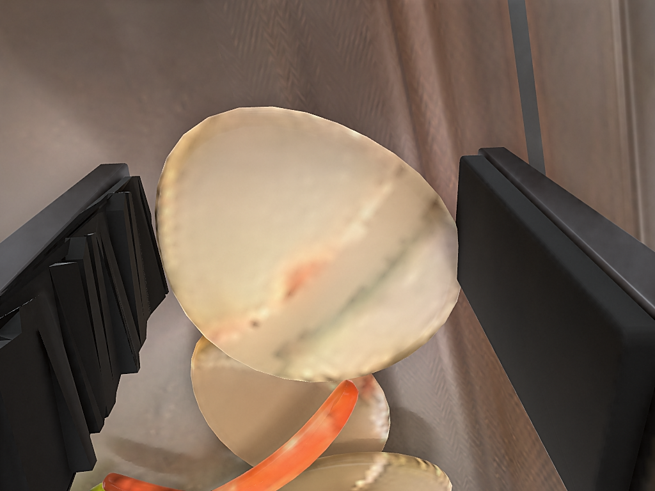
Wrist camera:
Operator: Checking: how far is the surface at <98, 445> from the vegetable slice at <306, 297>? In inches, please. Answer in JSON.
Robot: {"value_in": 2.9}
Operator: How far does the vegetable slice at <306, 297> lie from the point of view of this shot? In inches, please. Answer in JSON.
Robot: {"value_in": 3.5}
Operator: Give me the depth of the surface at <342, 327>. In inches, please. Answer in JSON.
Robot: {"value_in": 3.6}
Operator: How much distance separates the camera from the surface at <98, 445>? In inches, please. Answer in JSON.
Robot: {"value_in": 5.1}
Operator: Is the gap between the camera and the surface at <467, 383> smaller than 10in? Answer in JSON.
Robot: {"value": true}
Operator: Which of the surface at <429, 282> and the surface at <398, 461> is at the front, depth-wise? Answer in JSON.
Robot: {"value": "surface at <429, 282>"}
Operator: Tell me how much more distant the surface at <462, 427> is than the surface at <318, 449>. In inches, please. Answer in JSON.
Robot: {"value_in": 1.3}
